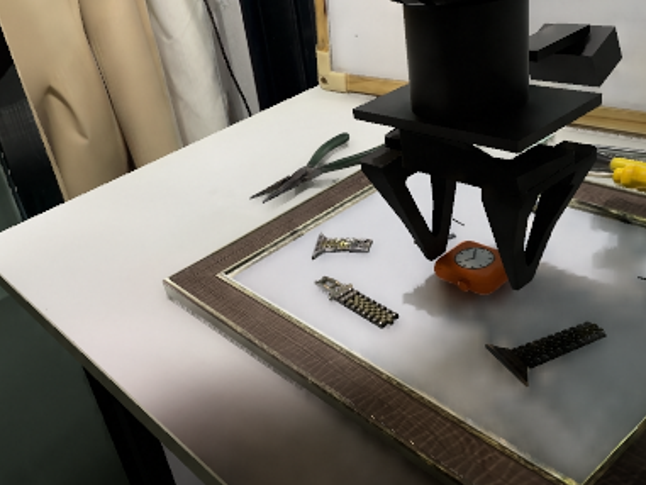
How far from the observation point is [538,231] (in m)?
0.379

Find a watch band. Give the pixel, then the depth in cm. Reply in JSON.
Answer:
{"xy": [585, 331], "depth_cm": 36.5}

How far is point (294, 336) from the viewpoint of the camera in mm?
390

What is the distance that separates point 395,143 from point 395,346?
11.3cm

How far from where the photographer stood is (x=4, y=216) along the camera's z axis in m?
0.645

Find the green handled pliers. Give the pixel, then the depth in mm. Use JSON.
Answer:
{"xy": [350, 161], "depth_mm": 566}

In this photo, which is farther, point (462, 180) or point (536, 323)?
point (536, 323)

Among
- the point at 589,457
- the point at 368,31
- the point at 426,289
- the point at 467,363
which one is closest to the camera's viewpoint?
the point at 589,457

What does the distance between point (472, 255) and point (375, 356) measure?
0.093 meters

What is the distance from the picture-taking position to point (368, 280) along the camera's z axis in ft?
1.427

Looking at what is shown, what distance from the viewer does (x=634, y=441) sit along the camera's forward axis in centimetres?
30.1

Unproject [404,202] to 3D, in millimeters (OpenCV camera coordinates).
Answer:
(45, -22, 396)

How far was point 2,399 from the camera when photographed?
0.696 metres

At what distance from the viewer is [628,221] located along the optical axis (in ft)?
1.463

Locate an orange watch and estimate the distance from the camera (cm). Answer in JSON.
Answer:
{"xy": [460, 265], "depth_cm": 41.4}

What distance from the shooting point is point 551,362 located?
1.160 ft

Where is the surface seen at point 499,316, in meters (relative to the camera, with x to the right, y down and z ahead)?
(0.095, 0.040, 0.389)

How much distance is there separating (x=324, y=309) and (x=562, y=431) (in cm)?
15.0

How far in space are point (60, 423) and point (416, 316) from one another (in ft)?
1.718

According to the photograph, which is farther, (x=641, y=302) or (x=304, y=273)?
(x=304, y=273)
